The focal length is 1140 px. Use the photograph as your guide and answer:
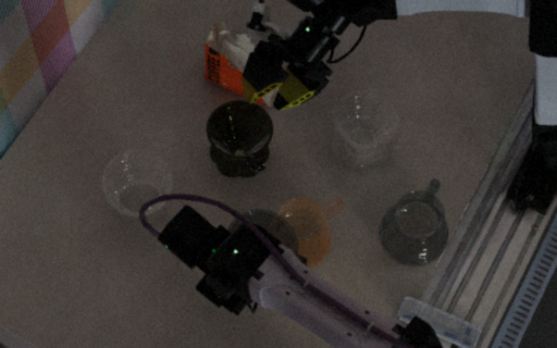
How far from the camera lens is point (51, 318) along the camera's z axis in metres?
1.72

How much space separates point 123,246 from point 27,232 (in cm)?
15.3

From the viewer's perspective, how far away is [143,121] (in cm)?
189.4

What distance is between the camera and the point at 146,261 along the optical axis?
1774mm

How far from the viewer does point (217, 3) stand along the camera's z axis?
2.02m

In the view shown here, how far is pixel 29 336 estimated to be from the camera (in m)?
1.71

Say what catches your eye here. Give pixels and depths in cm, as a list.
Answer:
- dark green dripper [227, 133]: 184.6 cm
- grey pitcher [409, 232]: 180.9 cm

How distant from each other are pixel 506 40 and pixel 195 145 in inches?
22.95

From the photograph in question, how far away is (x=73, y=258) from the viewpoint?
69.76 inches

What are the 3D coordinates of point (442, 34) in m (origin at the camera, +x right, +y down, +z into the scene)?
(0.288, -0.246, 2.000)

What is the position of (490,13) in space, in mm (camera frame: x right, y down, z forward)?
(377, -286, 2026)

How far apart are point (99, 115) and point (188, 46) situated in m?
0.20

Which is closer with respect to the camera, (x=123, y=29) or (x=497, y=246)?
(x=497, y=246)

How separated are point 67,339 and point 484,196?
2.326 feet

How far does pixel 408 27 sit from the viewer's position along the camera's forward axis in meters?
2.00

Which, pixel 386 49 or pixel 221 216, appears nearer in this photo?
pixel 221 216

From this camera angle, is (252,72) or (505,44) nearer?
(252,72)

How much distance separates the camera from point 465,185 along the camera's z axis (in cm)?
185.8
